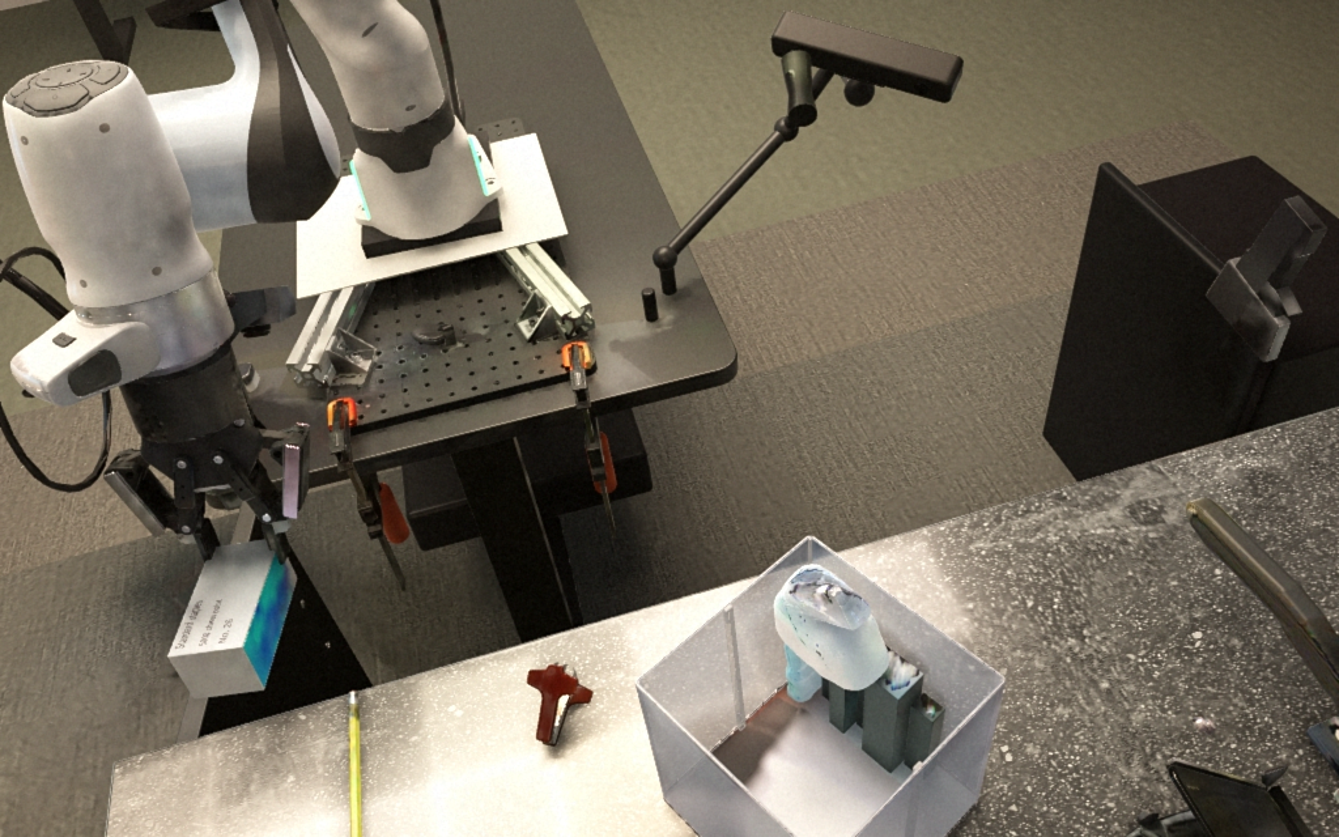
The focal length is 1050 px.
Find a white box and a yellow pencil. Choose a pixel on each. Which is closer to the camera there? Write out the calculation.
White box: pixel (242, 629), depth ≈ 71.2 cm
Yellow pencil: pixel (352, 696), depth ≈ 79.0 cm
Depths: 71.2 < 79.0
Answer: white box
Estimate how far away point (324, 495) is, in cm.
213.3
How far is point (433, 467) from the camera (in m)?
1.78
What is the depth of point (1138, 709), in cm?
72.5
